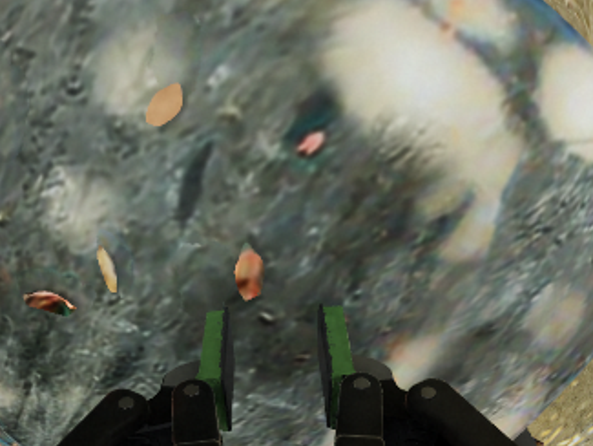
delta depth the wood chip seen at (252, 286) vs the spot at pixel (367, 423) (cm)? approx. 8.4 cm
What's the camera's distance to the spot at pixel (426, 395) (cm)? approx. 10.6 cm
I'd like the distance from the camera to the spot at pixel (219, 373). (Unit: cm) approx. 11.9 cm
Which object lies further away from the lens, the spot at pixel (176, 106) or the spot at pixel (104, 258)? the spot at pixel (104, 258)
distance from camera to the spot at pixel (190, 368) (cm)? approx. 12.6 cm
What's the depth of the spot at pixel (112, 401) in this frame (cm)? approx. 10.4 cm
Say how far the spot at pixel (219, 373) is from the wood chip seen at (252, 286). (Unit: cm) approx. 6.7 cm
